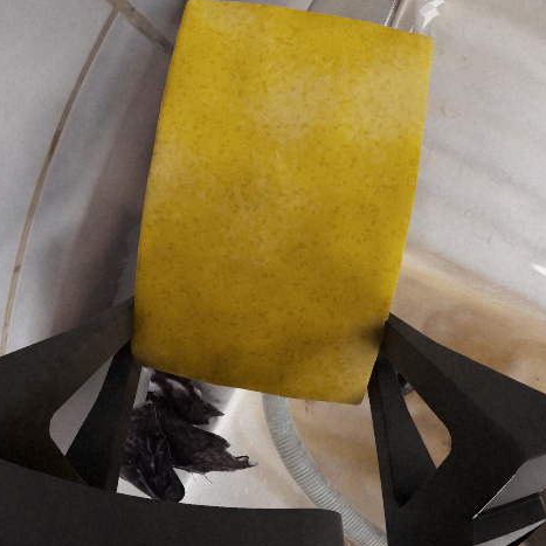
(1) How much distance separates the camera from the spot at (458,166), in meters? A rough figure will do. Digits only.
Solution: 0.19
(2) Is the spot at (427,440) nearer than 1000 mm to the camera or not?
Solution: yep
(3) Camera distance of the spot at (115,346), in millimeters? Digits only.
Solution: 90
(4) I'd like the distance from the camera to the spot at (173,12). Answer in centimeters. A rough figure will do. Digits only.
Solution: 20
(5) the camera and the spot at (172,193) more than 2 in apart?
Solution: yep
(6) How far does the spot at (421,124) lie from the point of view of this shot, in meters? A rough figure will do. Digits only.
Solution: 0.09
